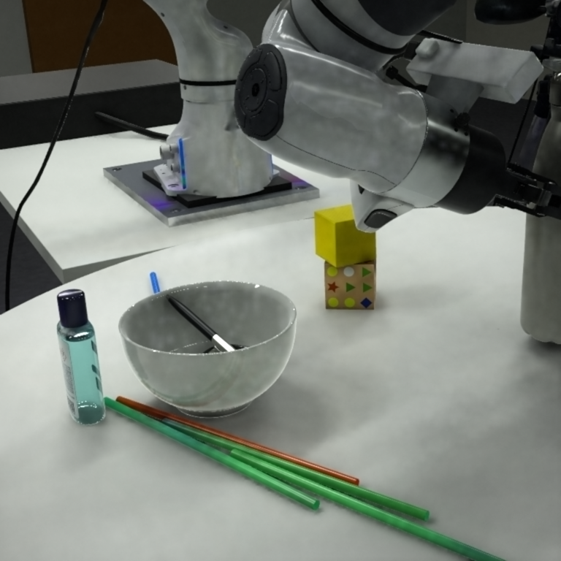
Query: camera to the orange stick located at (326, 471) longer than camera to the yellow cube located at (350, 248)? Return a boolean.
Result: false
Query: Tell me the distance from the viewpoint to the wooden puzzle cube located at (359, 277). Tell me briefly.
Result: Looks like 970 mm.
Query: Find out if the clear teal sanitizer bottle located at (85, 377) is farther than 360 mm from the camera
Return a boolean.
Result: true
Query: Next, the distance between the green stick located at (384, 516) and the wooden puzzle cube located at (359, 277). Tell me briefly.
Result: The distance is about 374 mm.
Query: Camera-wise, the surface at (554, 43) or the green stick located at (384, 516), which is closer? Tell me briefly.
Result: I'd say the green stick located at (384, 516).
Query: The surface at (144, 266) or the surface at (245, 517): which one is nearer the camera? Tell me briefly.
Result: The surface at (245, 517) is closer.
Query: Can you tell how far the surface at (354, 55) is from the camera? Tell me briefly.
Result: Close to 703 mm.
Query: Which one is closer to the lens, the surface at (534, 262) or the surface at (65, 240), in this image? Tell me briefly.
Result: Looks like the surface at (534, 262).
